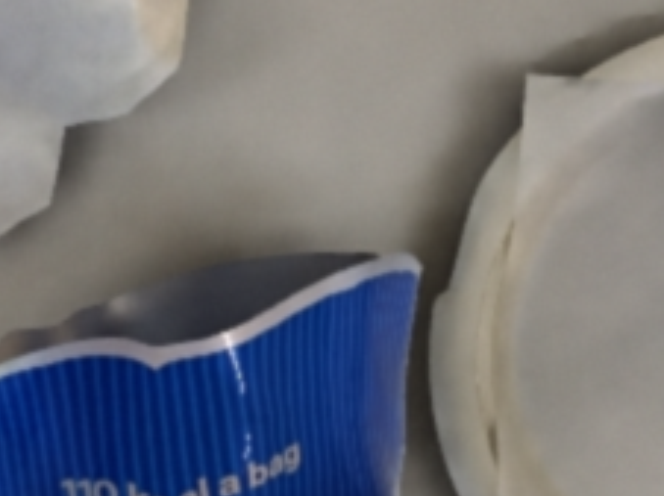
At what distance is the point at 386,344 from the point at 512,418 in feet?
0.207

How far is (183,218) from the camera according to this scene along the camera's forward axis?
23.8 cm

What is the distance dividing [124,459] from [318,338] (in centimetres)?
4.0

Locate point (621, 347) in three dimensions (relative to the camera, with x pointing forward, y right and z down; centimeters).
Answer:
(24.4, 6.7, 2.4)

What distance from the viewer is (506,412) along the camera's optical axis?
240 mm

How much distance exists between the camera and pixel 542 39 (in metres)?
0.245

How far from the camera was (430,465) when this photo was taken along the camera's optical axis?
24.8cm

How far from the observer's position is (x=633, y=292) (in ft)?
0.800

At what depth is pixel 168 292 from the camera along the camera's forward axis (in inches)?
8.35

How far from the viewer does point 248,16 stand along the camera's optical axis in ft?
0.778

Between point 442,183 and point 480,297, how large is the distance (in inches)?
1.19

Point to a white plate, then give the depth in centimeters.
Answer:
[483,271], 23.1 centimeters

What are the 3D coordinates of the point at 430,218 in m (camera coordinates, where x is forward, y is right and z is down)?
(0.244, 0.023, -0.007)

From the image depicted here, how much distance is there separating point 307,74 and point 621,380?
0.103 m

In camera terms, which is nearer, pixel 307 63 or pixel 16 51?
pixel 16 51

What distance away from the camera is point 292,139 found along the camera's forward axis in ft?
0.787
